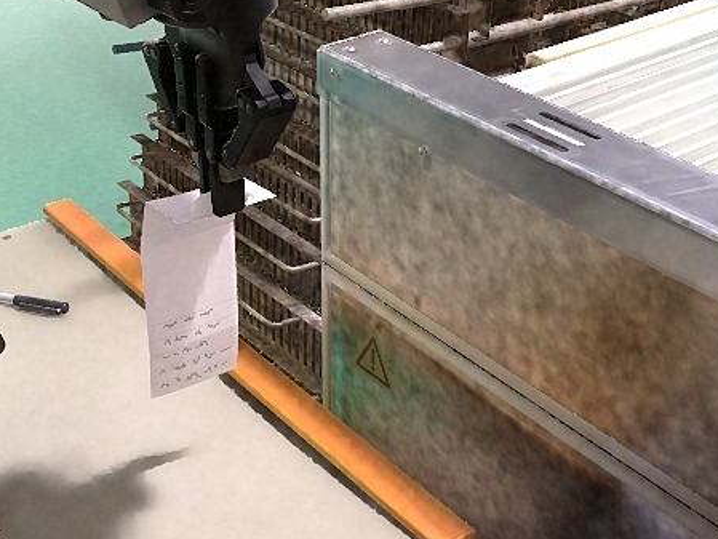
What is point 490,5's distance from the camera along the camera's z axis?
110.1cm

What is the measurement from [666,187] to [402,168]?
21.9cm

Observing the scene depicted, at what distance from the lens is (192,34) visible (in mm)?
684

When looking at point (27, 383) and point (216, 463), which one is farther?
point (27, 383)

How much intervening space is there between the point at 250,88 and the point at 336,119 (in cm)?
25.1

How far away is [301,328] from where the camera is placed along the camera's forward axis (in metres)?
1.212

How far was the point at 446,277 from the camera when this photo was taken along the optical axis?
0.860 metres

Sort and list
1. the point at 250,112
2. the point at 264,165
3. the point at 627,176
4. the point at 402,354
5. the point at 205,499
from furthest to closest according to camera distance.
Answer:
the point at 264,165
the point at 402,354
the point at 205,499
the point at 627,176
the point at 250,112

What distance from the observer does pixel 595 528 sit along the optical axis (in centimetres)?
81.7

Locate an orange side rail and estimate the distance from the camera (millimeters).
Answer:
(387,491), 847 millimeters

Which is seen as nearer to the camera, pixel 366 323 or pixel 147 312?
pixel 147 312

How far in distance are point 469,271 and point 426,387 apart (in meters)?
0.130

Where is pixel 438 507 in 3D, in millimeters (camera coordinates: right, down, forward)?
(56, 166, 833)

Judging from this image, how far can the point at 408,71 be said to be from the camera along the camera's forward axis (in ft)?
2.801

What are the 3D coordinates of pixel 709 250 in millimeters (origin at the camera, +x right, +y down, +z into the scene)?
(192, -10, 661)

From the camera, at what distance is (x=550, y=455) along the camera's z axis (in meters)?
0.830

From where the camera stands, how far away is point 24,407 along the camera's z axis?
95.9 cm

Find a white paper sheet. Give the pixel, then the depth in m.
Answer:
[195,291], 0.825 m

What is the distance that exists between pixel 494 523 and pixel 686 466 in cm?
21.9
